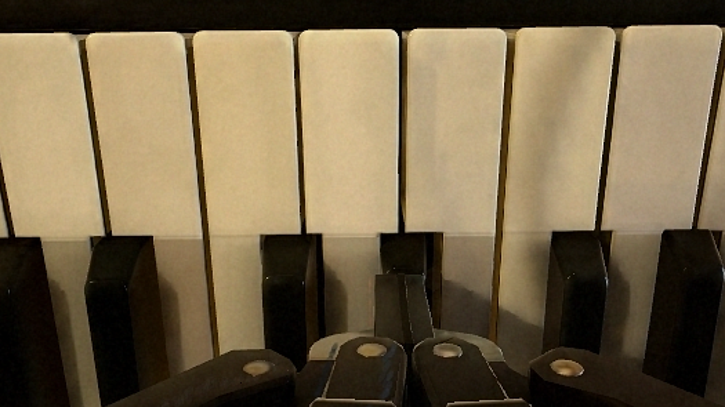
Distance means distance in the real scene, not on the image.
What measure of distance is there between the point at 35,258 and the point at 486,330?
4.51 inches

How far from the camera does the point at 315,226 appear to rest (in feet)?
0.51

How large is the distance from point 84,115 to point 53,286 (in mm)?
45

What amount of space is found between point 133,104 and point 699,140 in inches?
5.12

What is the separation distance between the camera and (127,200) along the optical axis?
15.4 cm

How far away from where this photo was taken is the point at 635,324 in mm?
164

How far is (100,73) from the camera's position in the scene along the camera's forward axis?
14.5 centimetres

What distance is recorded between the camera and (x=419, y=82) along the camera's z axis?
0.475 feet

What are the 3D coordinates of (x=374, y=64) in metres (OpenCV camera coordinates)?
(0.003, -0.031, 0.144)

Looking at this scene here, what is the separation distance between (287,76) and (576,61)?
6.4 centimetres

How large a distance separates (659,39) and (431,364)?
0.298 ft

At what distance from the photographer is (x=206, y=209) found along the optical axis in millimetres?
162

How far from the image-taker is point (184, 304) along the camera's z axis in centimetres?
16.3

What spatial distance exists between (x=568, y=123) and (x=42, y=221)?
0.414ft

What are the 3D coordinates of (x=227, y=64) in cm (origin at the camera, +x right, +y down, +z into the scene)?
(-3.0, -3.1, 14.4)

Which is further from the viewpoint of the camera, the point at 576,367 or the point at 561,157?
the point at 561,157

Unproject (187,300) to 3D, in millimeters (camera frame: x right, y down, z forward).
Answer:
(-44, 24, 163)

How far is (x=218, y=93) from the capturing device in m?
0.15

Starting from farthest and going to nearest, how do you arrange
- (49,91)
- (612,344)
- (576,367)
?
1. (612,344)
2. (49,91)
3. (576,367)

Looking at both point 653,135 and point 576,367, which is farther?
point 653,135

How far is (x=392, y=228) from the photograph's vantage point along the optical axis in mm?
156

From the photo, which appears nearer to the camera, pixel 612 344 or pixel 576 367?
pixel 576 367

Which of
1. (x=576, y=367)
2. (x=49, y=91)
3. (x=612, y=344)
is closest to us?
(x=576, y=367)
